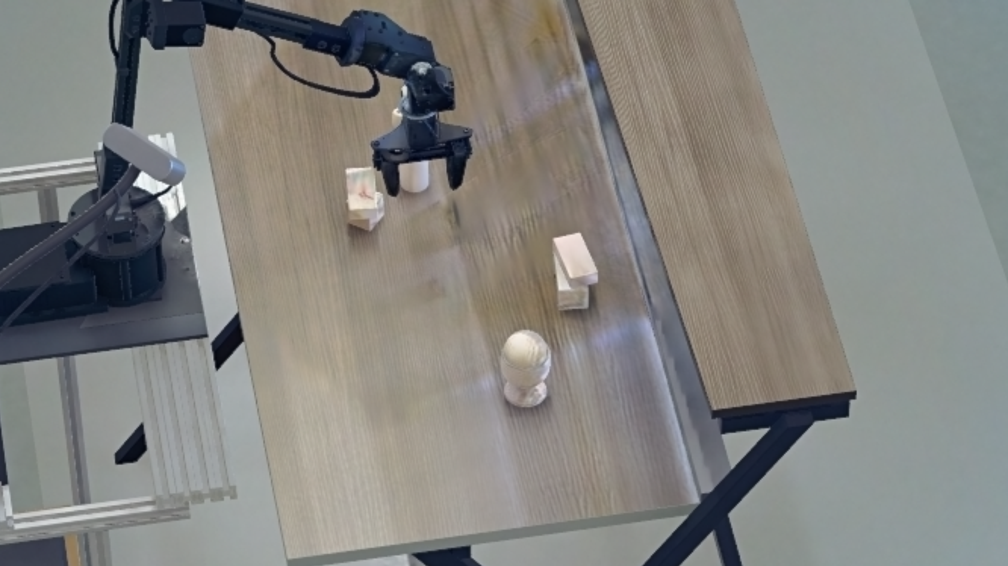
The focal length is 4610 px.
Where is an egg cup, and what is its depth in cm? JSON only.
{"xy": [516, 388], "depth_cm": 453.1}
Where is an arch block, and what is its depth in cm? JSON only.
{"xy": [568, 301], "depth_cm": 461.2}
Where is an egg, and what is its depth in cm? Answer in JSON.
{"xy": [519, 354], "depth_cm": 448.2}
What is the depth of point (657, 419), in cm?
451.6
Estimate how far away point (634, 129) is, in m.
4.613
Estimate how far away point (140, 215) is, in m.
4.593
